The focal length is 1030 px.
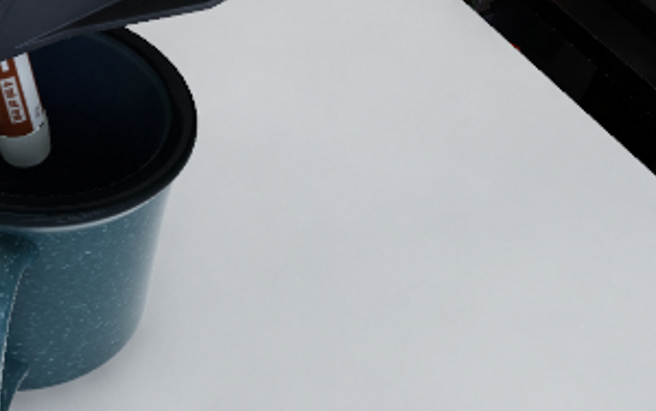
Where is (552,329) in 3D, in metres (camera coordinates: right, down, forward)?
(0.098, 0.054, 0.447)

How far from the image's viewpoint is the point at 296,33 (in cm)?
55.4

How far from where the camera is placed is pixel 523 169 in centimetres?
52.2

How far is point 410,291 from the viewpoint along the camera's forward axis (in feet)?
1.447

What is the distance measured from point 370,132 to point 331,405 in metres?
0.167

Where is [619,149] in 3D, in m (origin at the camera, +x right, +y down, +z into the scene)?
(0.160, -0.031, 0.557)

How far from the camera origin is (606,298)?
0.470 m

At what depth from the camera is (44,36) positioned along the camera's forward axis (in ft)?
1.054

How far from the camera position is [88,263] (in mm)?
321

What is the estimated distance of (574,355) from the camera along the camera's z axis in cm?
44.0

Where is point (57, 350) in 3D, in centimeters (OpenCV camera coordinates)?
(-9.0, 4.8, 34.6)

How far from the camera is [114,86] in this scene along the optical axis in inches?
14.44

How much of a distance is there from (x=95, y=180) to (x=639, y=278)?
0.258 m

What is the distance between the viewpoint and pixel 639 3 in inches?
24.46

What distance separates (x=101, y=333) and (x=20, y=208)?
77 millimetres

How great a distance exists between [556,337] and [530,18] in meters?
0.318
